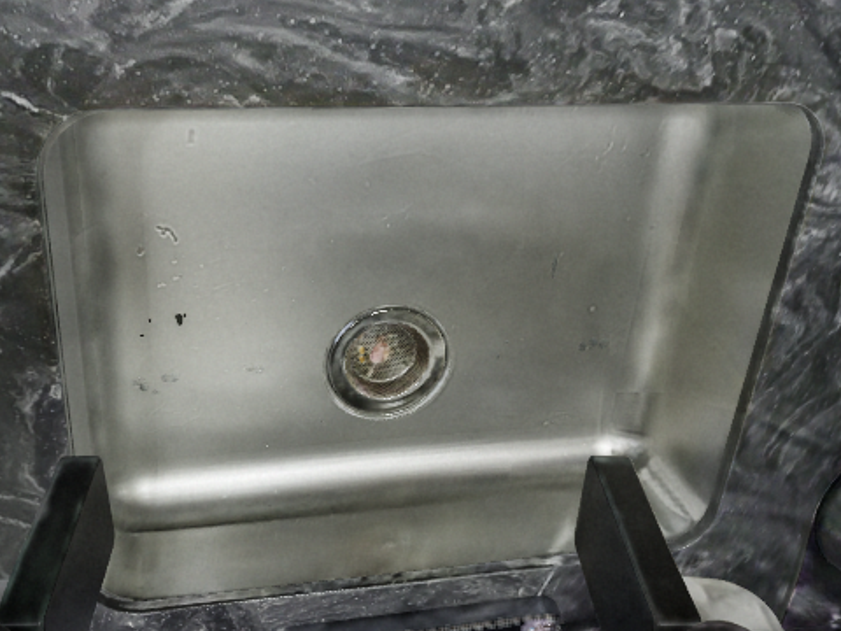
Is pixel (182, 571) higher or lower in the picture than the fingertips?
Lower.
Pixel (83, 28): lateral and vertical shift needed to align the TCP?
Left by 14.0 cm, up by 0.0 cm.
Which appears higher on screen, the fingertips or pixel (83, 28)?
Pixel (83, 28).
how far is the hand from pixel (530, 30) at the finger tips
42.7 cm.
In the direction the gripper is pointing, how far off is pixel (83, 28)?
36.1 cm.
